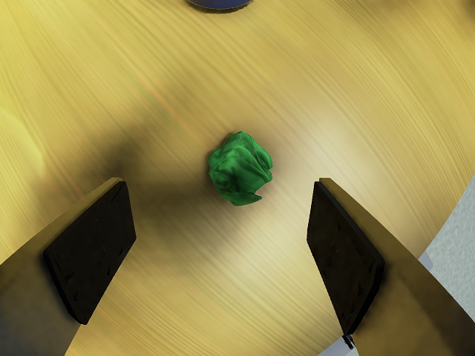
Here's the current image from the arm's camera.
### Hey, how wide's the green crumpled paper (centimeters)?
about 3.7 cm

